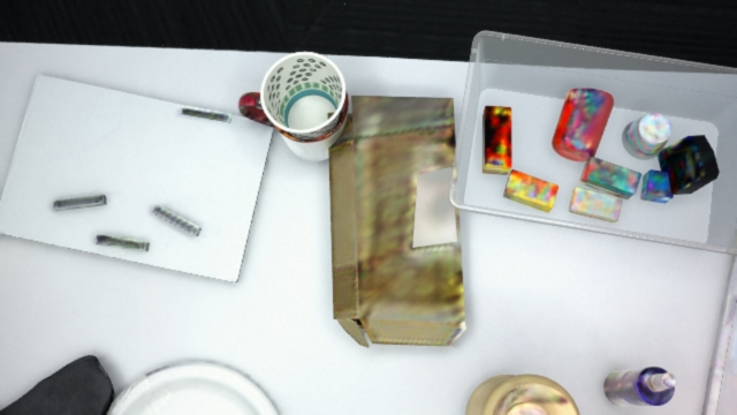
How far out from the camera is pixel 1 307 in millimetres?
1068

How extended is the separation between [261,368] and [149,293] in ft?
0.521

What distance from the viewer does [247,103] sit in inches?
39.92

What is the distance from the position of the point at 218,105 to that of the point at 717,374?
0.653 m

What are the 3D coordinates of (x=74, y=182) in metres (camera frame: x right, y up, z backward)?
(-0.348, 0.029, -1.085)

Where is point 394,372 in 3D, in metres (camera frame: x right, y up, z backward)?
(0.029, -0.187, -1.041)

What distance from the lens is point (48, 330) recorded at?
1061 mm

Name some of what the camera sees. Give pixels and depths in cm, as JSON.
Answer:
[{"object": "small purple bottle", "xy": [646, 385], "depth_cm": 90.0}, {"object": "brown package", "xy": [410, 226], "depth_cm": 100.5}, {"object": "white cup", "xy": [291, 78], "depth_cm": 100.7}, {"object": "green block", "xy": [592, 171], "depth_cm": 104.3}, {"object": "grey bar", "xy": [77, 203], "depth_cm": 106.8}]

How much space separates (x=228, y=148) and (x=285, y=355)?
0.829 feet

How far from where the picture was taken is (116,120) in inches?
43.26

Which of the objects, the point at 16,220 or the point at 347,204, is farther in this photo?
the point at 16,220

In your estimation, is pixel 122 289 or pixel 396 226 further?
pixel 122 289

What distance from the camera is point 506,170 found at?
1.053 m

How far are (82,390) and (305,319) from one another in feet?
0.849

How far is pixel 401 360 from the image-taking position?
104.3 centimetres

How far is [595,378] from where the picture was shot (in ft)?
3.389

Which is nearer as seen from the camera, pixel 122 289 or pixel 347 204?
pixel 347 204

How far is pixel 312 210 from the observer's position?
1.081m
